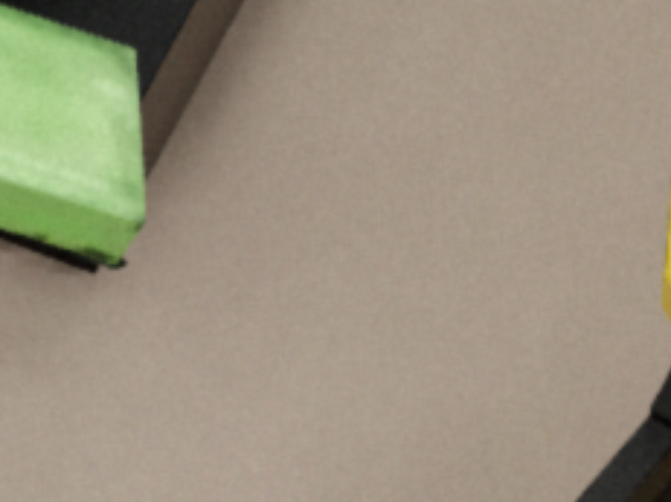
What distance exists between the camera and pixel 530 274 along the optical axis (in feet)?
3.048

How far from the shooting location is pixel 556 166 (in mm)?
939

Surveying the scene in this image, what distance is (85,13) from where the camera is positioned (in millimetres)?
919

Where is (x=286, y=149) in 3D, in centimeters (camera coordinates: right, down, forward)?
(-0.7, -1.3, 93.9)

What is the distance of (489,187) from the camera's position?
93.7 cm

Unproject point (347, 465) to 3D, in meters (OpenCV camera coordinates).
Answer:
(0.001, 0.028, 0.910)

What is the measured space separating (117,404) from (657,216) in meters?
0.078

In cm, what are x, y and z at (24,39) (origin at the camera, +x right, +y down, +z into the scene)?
(-2.9, -1.9, 65.1)

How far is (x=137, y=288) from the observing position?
0.924 meters

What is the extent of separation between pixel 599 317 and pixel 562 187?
21mm

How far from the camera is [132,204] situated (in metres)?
0.642

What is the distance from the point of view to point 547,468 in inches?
35.89

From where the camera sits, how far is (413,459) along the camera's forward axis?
0.911 meters

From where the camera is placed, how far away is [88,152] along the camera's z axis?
64.4 centimetres
